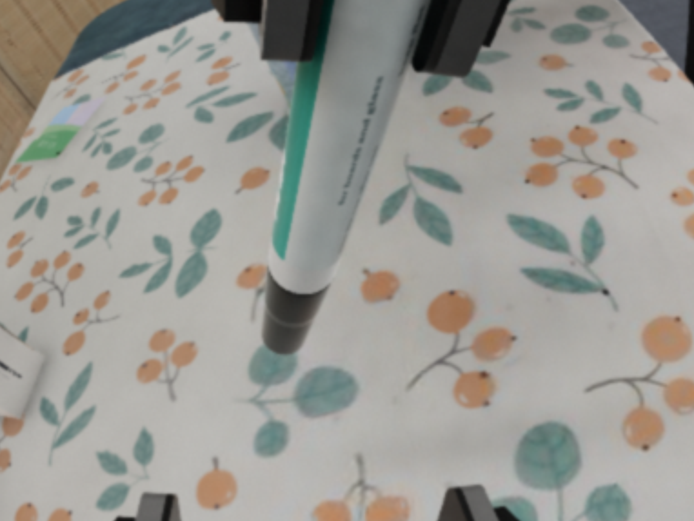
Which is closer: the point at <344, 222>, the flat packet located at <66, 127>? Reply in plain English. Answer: Measured from the camera, the closer of the point at <344, 222> and the flat packet located at <66, 127> is the point at <344, 222>.
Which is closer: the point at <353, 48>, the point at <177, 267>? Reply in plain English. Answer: Measured from the camera, the closer of the point at <353, 48> and the point at <177, 267> is the point at <353, 48>.
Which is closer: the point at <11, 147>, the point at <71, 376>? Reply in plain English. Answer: Measured from the camera, the closer of the point at <11, 147> and the point at <71, 376> is the point at <71, 376>.
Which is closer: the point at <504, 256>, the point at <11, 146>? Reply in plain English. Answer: Measured from the camera, the closer of the point at <504, 256> and the point at <11, 146> is the point at <504, 256>.
